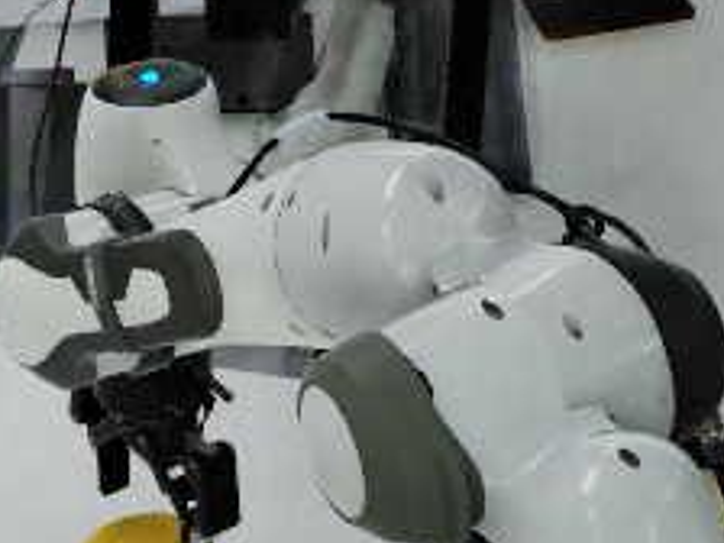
The point at (376,496) lies at a distance from the phone at (557,14) of about 1.42 m.
Along the camera's viewing axis, the point at (499,72) is 3.21 m out.
The camera's distance to the phone at (557,14) comes out to 3.30 m.
Of the point at (415,40) and the point at (376,496), the more distant from the viewpoint is the point at (415,40).
